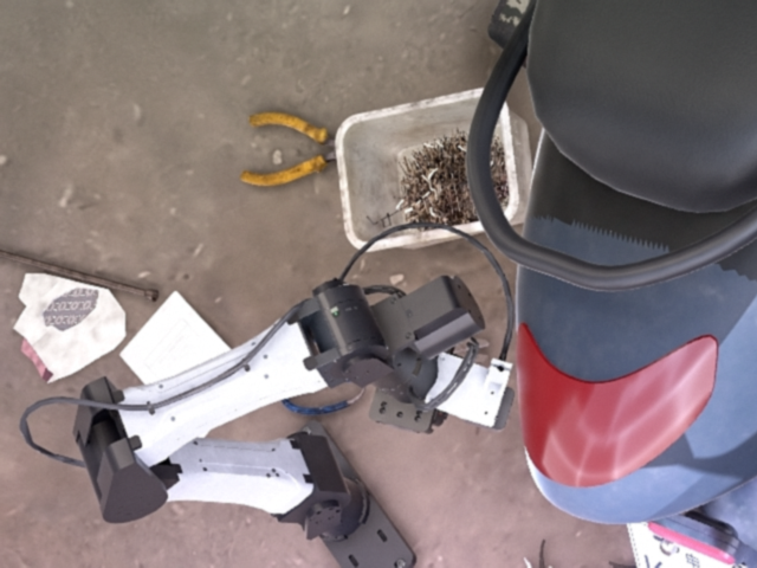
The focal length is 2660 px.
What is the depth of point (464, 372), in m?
2.434
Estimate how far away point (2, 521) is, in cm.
293.8
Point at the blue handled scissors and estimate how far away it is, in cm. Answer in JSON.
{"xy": [330, 407], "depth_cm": 279.7}
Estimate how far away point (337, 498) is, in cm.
264.0
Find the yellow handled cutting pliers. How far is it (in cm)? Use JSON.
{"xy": [319, 160], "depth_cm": 287.6}
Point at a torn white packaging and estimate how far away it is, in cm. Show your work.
Location: (45, 309)
Opposite edges: (23, 339), (108, 288)
Apparent span = √((108 − 23)² + (339 − 288)²) = 99 px
Physical span ≈ 11.7 cm
Depth = focal length × physical span ÷ apparent span = 2660 × 11.7 ÷ 99 = 314.4 cm
